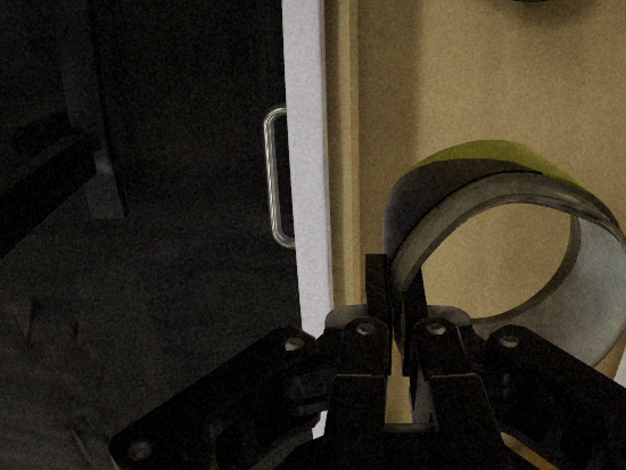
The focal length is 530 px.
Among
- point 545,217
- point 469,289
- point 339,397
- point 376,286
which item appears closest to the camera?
point 339,397

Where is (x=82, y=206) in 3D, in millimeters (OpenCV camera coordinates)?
(-525, -60, 1137)

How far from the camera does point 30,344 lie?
4.553ft

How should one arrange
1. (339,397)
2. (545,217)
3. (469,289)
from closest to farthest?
(339,397)
(545,217)
(469,289)

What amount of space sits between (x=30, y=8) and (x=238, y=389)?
1.110 m

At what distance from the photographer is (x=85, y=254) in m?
1.200

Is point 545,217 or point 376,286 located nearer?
point 376,286

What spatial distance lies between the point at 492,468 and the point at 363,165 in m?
0.326

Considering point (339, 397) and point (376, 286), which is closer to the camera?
point (339, 397)

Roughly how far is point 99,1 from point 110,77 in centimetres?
15.5

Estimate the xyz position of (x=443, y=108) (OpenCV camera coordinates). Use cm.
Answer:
(9.4, -9.2, 37.0)

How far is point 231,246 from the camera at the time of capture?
3.725 feet

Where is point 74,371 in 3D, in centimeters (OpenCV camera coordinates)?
(-69.4, 39.5, 141.1)

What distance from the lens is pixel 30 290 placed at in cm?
128.6

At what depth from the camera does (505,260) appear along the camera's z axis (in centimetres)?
42.4

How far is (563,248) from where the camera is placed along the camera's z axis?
1.352 ft

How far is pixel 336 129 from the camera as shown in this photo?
290 mm

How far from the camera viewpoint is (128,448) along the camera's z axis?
0.102 m

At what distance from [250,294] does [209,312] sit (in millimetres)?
121

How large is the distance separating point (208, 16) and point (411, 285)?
88.5 centimetres

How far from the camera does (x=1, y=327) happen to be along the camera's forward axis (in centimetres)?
137.5

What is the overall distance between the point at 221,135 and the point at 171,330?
0.528 metres
